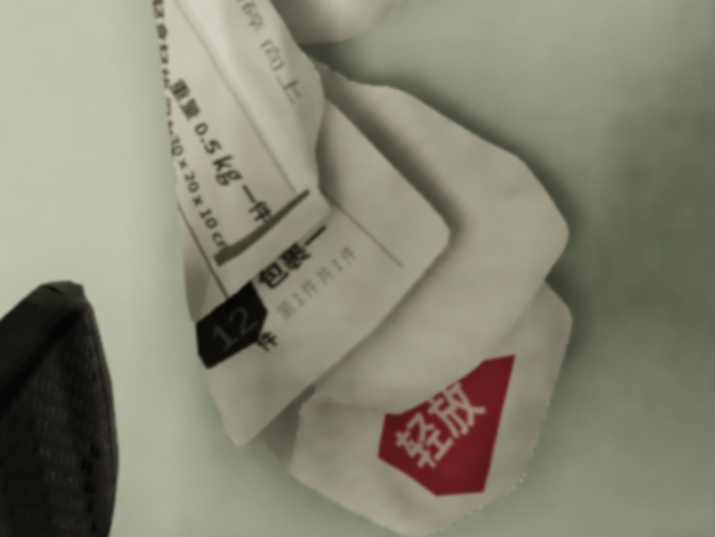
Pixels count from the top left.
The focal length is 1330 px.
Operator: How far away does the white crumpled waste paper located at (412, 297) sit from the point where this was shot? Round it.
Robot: 16cm.
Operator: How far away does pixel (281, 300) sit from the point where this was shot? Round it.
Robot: 16cm.
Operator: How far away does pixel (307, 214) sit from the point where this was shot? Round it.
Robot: 15cm.
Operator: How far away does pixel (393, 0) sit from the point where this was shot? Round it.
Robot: 17cm.
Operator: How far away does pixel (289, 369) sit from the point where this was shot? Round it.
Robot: 16cm.
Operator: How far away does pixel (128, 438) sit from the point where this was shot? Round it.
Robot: 18cm.
